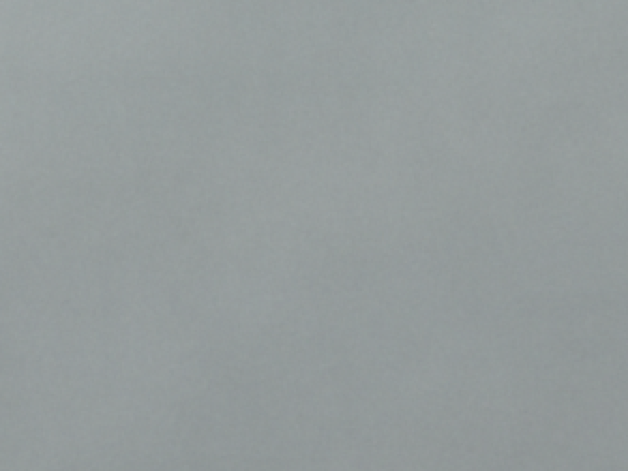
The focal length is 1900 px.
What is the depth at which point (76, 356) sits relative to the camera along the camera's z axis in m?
0.247

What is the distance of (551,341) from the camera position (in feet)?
0.872

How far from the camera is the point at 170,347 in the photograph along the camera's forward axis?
0.822ft

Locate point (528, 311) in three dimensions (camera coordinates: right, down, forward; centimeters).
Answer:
(2.9, 1.0, 26.4)

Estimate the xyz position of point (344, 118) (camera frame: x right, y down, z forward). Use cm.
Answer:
(0.4, -1.5, 25.2)

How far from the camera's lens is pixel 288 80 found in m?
0.248

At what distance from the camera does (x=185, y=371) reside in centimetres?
25.2

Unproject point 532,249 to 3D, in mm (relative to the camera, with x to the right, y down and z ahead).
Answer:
(29, 2, 263)

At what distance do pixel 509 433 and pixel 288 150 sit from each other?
51 millimetres

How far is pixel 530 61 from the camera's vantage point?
258mm

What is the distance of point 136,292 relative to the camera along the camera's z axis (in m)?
0.248

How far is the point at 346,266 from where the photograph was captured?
255mm

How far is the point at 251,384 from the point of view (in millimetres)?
255
